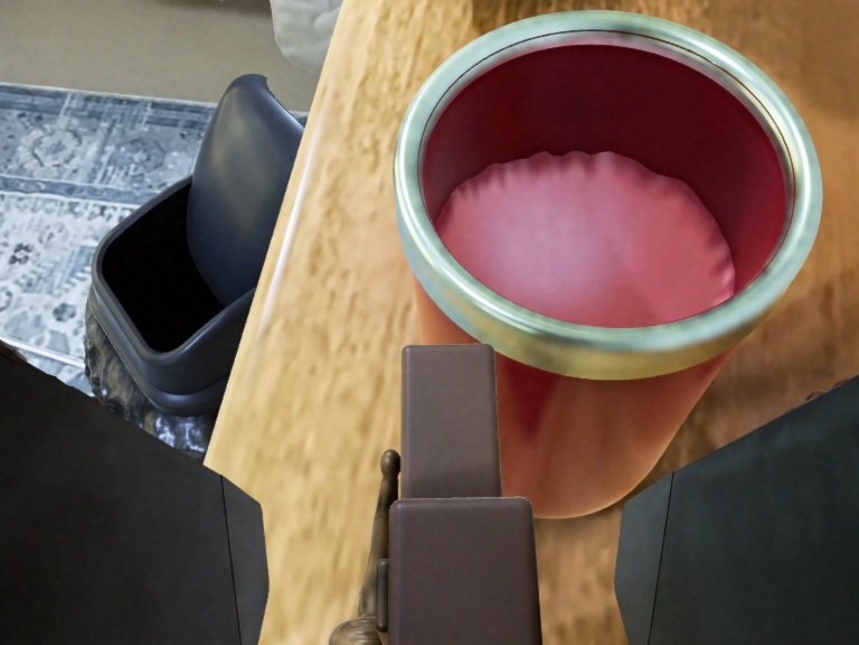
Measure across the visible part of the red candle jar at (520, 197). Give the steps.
Real span: about 7.0 cm
Edge pixels: (406, 110), (729, 357)
Span in pixels = sqrt((729 - 406)^2 + (357 - 110)^2) = 407 px
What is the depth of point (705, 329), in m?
0.130
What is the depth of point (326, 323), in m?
0.265
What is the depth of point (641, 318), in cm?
20.2
